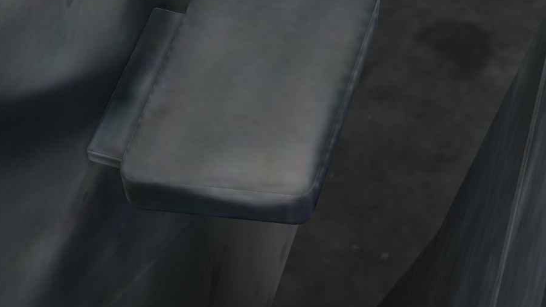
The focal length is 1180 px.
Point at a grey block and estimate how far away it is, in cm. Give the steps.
Position in the image: (200, 130)
Edge pixels: (163, 64), (343, 125)
Size in pixels = √((343 − 163)² + (125 − 64)²) = 190 px
True size ≈ 8.7 cm
Distance from the camera = focal length × true size / size in pixels = 1180 × 8.7 / 190 = 54.0 cm
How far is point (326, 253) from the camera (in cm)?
127.2
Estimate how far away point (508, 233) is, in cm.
50.5
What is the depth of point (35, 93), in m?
0.47
